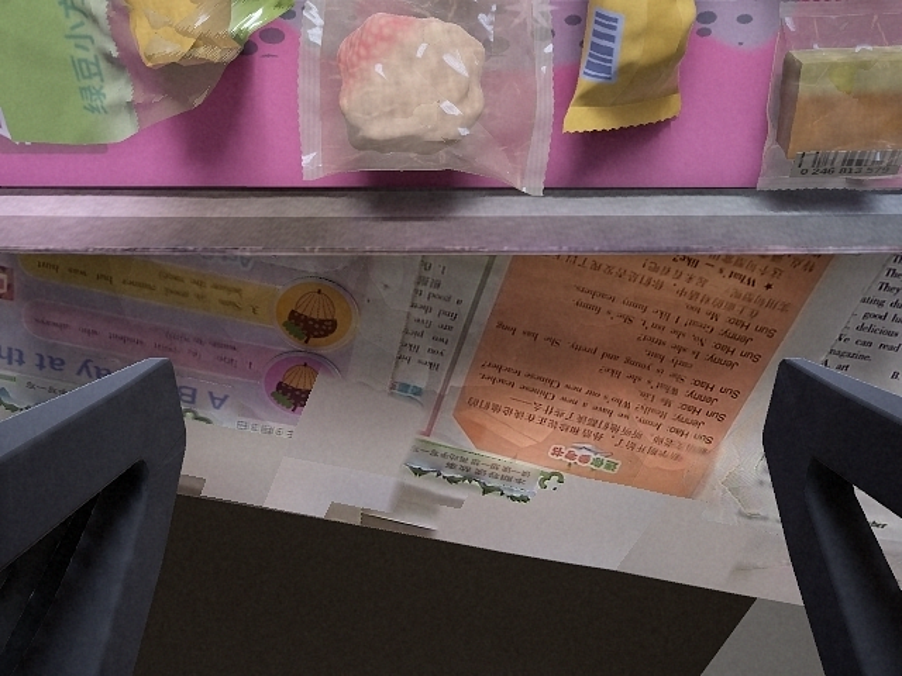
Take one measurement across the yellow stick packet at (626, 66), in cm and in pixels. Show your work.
True span ≈ 2.7 cm
Edge pixels: (581, 59), (679, 75)
Apparent span = √((679 − 581)² + (75 − 59)²) = 99 px
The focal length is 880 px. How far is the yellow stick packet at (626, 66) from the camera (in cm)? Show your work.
Depth = focal length × true span ÷ apparent span = 880 × 2.7 ÷ 99 = 24.0 cm
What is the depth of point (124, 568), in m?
0.102
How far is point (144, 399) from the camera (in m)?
0.106
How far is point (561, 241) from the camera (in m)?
0.239
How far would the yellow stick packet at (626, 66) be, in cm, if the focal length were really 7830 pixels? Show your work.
Depth = focal length × true span ÷ apparent span = 7830 × 2.7 ÷ 99 = 213.5 cm
